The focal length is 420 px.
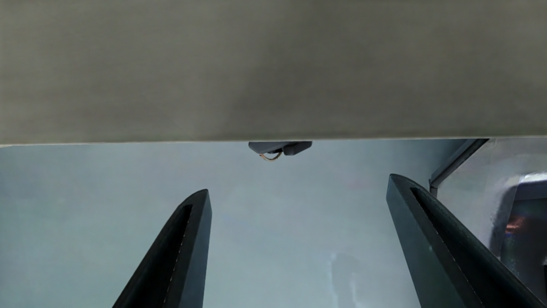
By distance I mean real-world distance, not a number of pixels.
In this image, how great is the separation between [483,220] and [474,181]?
0.054 metres

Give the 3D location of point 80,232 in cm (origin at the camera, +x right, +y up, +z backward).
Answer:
(-50.4, -20.4, -109.3)

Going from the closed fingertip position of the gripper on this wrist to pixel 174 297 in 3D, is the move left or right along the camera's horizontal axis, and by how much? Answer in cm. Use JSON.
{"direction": "left", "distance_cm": 2.7}

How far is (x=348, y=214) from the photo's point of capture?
0.864 metres

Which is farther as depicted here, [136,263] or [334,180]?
[136,263]

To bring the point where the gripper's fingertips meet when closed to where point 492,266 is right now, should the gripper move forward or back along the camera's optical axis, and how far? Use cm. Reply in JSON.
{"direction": "back", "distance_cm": 3.8}

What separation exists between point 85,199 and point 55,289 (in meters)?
0.299

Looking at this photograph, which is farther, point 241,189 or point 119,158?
point 119,158

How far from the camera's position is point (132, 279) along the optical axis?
8.7cm

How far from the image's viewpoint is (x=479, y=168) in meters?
0.558

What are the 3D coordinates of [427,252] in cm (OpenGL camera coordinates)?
(3.5, -2.2, -9.4)

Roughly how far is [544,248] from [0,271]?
1342 mm

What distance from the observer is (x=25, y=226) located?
1.150 m

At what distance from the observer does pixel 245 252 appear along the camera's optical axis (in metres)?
0.954

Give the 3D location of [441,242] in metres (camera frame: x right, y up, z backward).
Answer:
(0.037, -0.019, -0.092)

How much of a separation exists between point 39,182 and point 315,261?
29.56 inches

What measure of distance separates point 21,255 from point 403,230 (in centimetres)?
132.6

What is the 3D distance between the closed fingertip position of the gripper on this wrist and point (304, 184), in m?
0.762

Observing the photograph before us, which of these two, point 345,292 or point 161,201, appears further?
point 161,201

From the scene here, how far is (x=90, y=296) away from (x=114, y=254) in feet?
0.529

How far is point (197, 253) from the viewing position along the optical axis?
0.101 m

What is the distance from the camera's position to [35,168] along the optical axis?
1100 millimetres

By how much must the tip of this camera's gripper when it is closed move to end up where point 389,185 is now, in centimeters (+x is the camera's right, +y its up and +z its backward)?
(2.6, 0.2, 0.1)

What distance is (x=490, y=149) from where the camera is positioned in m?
0.547

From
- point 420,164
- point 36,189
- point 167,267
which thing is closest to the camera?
point 167,267

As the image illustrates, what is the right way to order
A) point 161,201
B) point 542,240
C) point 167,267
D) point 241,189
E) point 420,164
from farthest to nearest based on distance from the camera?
point 161,201 → point 241,189 → point 420,164 → point 542,240 → point 167,267

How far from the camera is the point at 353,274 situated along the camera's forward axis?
34.84 inches
